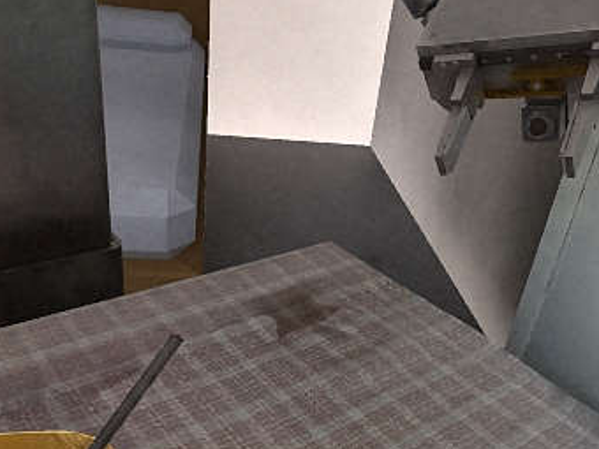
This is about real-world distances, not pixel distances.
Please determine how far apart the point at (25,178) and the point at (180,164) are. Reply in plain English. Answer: In the real scene, the point at (25,178) and the point at (180,164) are separated by 3.3 feet, point to point.
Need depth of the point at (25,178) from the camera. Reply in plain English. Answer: The point at (25,178) is at a depth of 2.2 feet.
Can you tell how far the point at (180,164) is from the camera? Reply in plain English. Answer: The z-distance from the camera to the point at (180,164) is 5.5 feet.
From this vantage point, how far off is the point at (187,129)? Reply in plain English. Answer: The distance from the camera to the point at (187,129) is 6.4 feet.
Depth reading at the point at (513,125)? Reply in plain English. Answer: The camera's distance to the point at (513,125) comes out to 6.2 feet.
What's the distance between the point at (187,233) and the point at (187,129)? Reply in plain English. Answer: Measured point to point, the point at (187,233) and the point at (187,129) are 1.7 feet apart.
